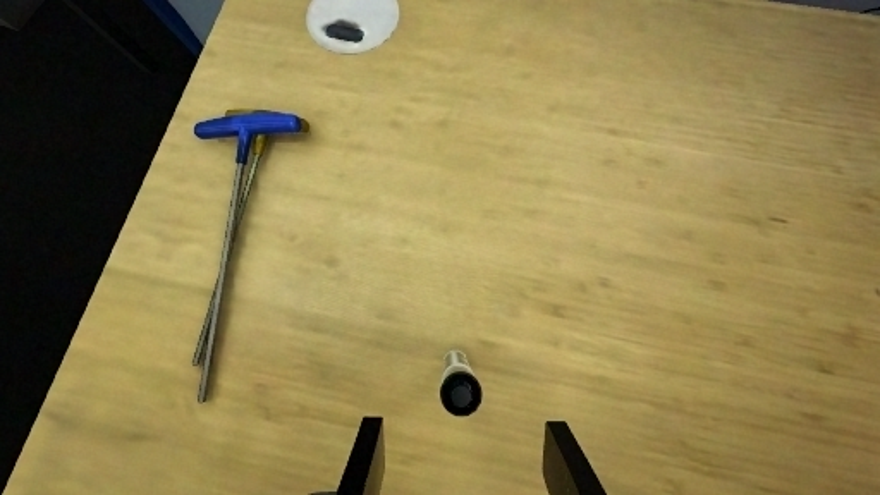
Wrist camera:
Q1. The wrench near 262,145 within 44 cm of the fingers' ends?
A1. Yes

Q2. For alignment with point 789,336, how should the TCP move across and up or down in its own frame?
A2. 26.9 cm right; 2.5 cm down

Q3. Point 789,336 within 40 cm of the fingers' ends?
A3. Yes

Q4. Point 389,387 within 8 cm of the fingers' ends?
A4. No

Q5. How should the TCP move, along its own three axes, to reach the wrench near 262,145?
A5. 17.1 cm left; 13.1 cm up; 20.1 cm forward

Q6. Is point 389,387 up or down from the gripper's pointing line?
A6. Down

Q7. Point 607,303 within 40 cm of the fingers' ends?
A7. Yes

